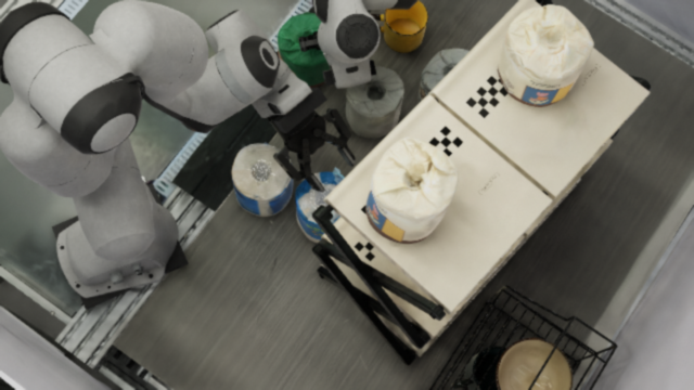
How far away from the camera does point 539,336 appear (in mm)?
1887

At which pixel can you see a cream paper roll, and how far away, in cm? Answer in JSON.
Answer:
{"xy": [547, 48], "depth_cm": 146.5}

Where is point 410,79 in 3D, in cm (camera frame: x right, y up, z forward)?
(12.6, 22.9, 204.2)

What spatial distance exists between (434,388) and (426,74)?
1.906 feet

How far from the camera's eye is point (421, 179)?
140.8cm

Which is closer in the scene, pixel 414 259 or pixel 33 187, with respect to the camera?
pixel 414 259

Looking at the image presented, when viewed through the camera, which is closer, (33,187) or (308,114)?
(308,114)

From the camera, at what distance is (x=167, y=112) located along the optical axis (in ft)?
5.133

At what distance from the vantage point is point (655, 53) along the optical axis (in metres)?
2.074

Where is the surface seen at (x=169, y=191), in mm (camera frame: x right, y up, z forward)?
(-339, 7, 1965)

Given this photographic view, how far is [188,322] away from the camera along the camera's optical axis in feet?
6.193

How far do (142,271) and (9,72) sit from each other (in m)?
0.646

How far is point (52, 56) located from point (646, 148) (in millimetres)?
1215

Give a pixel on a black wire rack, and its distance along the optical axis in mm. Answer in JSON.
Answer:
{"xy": [613, 347], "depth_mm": 1671}

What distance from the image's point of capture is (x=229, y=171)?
1.975 meters

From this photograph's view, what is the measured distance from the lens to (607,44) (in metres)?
2.076

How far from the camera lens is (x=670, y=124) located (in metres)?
2.030

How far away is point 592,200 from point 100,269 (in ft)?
3.055
